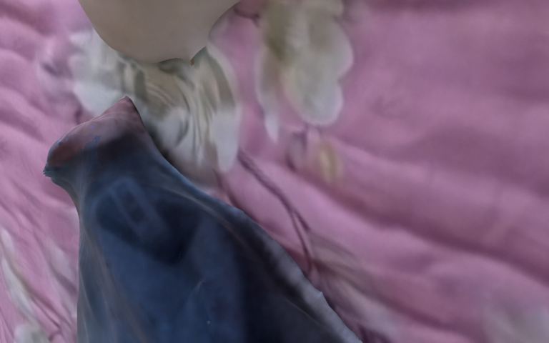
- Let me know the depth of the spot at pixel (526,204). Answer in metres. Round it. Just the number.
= 0.18
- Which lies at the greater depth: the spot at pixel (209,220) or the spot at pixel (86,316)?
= spot at pixel (86,316)
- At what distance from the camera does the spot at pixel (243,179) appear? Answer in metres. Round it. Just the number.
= 0.27
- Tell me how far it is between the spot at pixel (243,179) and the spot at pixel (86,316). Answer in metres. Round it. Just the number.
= 0.14
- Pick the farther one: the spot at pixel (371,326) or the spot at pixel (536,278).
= spot at pixel (371,326)
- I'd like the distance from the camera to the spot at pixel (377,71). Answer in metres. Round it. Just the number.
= 0.20
